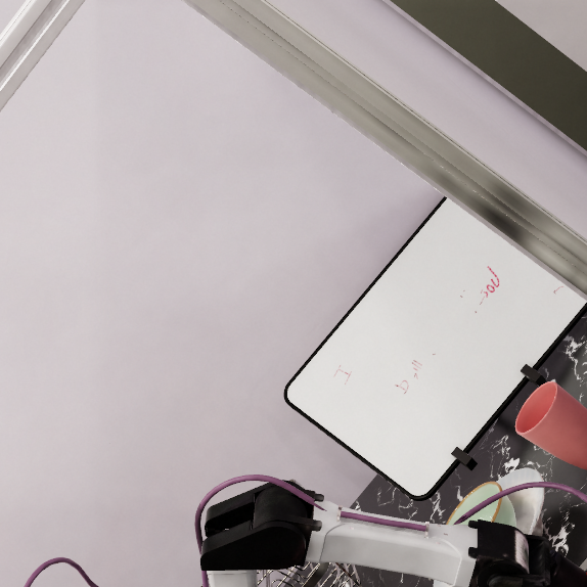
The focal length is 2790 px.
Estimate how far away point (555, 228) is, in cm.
275.5
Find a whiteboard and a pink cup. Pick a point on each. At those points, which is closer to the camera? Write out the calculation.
Whiteboard: pixel (486, 318), depth ≈ 381.3 cm
Pink cup: pixel (562, 429), depth ≈ 342.6 cm
Compare the depths: 342.6 < 381.3
Answer: pink cup
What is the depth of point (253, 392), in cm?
401.3
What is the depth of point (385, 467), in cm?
378.1
